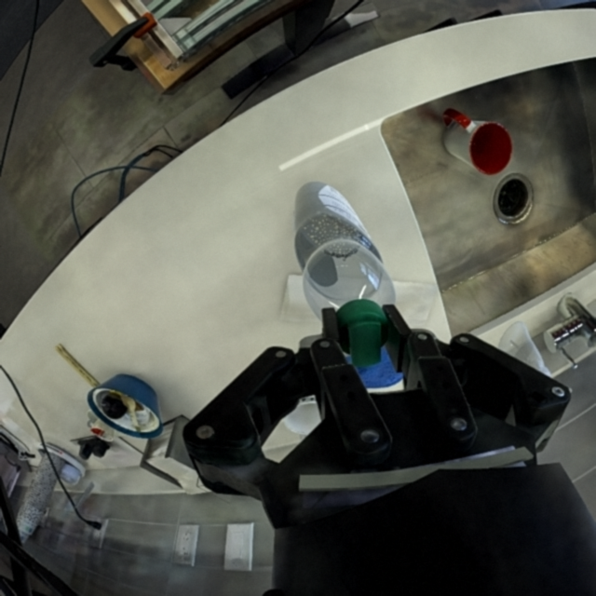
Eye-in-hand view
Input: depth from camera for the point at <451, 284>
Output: 0.632 m
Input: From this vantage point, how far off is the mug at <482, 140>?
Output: 0.433 m
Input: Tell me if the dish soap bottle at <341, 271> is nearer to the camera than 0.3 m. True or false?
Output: True
